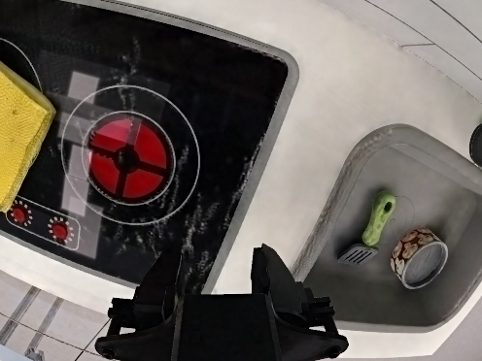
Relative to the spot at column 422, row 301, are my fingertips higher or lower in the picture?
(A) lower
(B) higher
B

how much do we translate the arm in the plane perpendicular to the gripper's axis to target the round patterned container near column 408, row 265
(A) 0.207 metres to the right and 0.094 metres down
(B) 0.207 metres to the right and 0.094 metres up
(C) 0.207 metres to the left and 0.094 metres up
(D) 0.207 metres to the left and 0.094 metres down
A

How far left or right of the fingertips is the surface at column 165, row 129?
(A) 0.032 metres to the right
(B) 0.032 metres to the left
B

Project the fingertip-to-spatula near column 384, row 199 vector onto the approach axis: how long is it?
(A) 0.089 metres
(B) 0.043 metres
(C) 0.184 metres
A

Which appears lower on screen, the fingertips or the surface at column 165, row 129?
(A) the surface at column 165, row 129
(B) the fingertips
B

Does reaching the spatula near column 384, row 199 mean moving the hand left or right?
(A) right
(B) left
A

